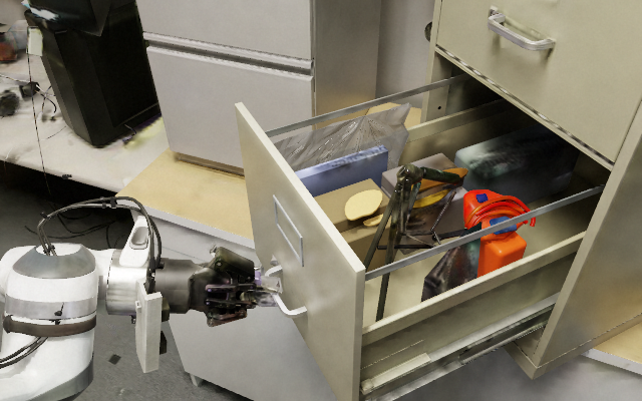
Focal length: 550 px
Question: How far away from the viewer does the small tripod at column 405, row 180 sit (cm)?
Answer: 73.1 cm

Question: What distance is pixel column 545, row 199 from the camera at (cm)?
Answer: 104.0 cm

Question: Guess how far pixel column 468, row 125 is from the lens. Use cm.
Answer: 99.4 cm

